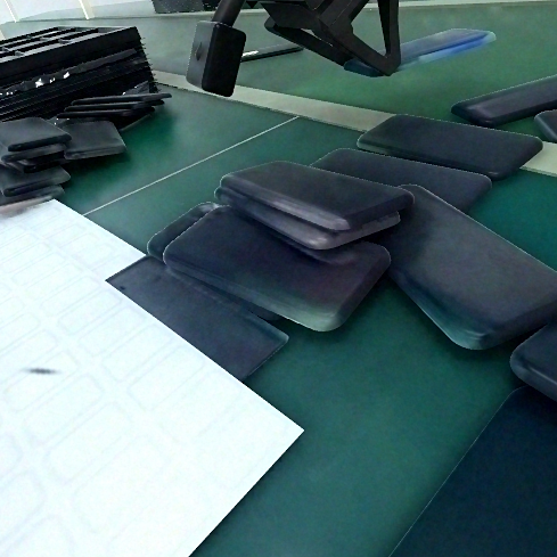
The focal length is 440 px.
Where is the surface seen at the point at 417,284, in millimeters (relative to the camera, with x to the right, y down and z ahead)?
(58, 2, 186)

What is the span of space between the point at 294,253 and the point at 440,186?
0.106 metres

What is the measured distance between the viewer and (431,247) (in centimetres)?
20.2

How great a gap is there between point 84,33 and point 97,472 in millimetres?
700

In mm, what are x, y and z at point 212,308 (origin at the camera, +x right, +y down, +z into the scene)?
(-32, 14, 218)

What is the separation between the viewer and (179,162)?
0.386 m

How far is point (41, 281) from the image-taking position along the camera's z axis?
26.7 centimetres

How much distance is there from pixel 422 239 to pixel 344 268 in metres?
0.043

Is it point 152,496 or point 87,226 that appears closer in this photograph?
point 152,496

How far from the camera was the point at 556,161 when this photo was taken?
0.262m

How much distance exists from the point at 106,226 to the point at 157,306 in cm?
12.0

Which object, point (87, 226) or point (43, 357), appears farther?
point (87, 226)

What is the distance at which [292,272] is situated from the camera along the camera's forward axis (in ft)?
0.666

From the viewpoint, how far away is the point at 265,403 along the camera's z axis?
0.168 meters

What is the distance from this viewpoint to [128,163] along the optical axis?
1.341ft

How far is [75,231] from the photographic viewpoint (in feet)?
1.027

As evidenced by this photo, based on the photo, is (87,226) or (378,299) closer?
(378,299)

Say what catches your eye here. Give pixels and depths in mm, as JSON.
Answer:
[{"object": "dark blue slab", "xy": [434, 50], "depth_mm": 337}, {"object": "large white sheet", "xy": [113, 256], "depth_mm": 276}]
